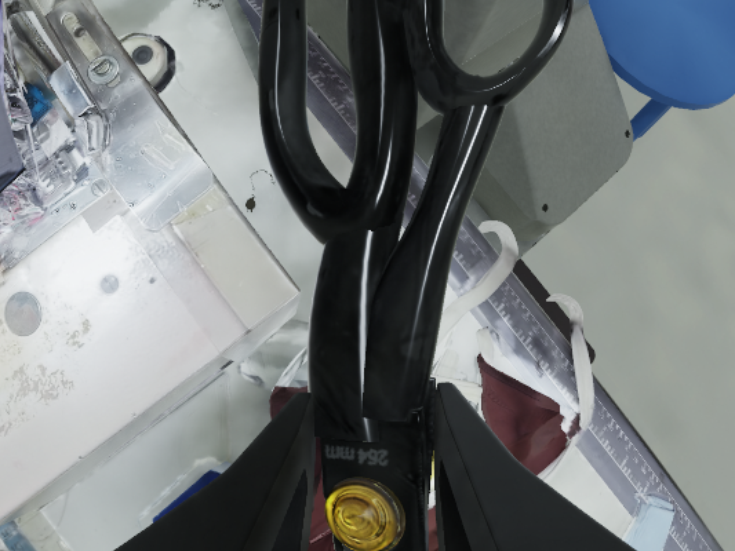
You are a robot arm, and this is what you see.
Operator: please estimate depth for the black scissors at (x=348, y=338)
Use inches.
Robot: 4.4 inches
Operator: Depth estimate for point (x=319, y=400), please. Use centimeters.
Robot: 11.4 centimeters
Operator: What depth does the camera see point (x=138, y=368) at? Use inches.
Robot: 8.4 inches
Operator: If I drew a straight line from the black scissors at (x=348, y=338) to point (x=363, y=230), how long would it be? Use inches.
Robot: 0.8 inches
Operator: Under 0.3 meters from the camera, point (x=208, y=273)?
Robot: Yes
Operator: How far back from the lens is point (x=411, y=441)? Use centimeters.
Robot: 10.8 centimeters
